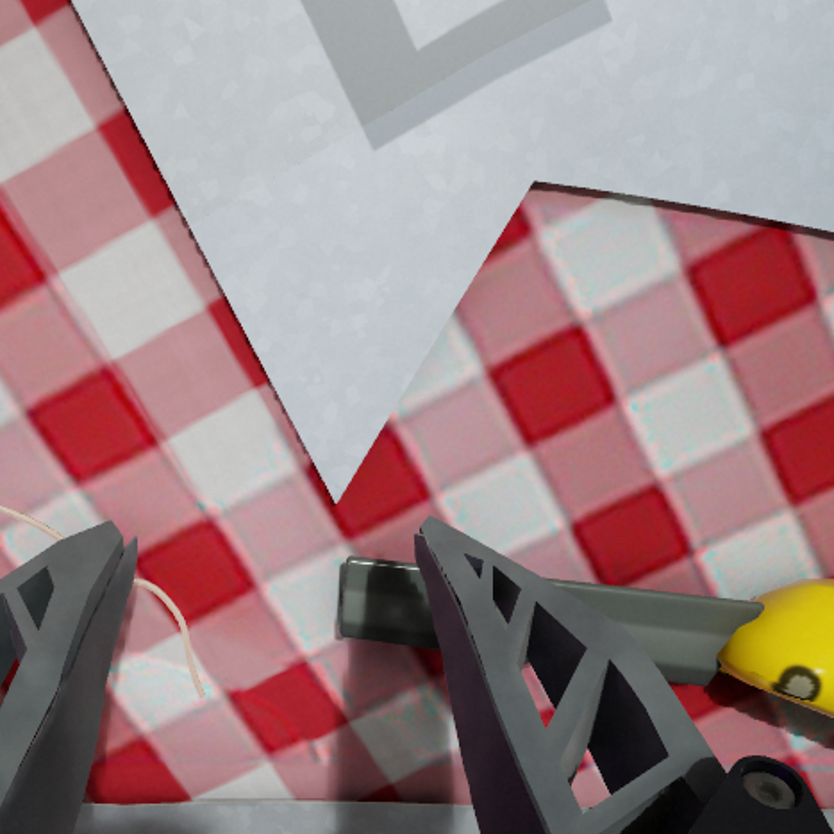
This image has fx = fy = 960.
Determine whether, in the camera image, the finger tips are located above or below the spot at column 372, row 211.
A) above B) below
B
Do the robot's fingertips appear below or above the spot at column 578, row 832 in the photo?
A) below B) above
B
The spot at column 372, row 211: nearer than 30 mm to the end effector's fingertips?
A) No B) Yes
A
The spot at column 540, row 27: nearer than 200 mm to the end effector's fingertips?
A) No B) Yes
B
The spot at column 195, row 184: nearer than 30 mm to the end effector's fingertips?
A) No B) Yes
A
